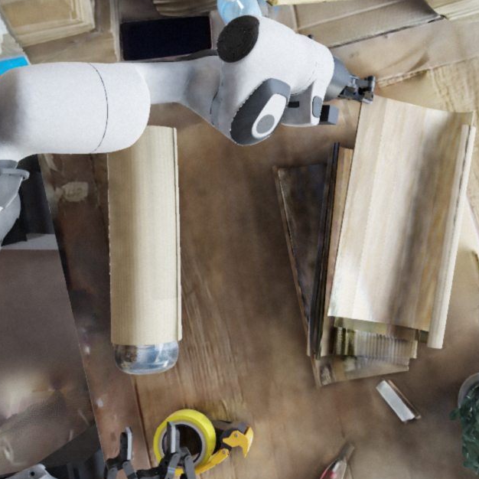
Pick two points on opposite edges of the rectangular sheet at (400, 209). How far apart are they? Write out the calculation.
True size: about 39.1 cm
Opposite edges: (381, 322), (418, 105)
Size in the image = sqrt((418 - 381)^2 + (322 - 105)^2) = 220 px
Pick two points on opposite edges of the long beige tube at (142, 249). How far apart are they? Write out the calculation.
True size: about 12.9 cm
Opposite edges: (109, 250), (179, 249)
Size in the image = sqrt((179 - 109)^2 + (250 - 249)^2) = 70 px
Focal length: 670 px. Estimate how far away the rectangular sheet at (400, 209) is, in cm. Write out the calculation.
Distance from the camera = focal length * true size / size in the image = 670 * 39.1 / 220 = 119.1 cm
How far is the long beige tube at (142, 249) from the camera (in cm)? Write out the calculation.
Distance from the camera = focal length * true size / size in the image = 670 * 12.9 / 70 = 123.5 cm
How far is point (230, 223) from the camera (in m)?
1.29
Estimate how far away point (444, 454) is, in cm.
120.0
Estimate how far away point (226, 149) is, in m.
1.30
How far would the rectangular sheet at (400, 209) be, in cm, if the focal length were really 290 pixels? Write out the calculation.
Distance from the camera = focal length * true size / size in the image = 290 * 39.1 / 220 = 51.5 cm
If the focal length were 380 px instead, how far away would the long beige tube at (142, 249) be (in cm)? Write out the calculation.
Distance from the camera = focal length * true size / size in the image = 380 * 12.9 / 70 = 70.0 cm
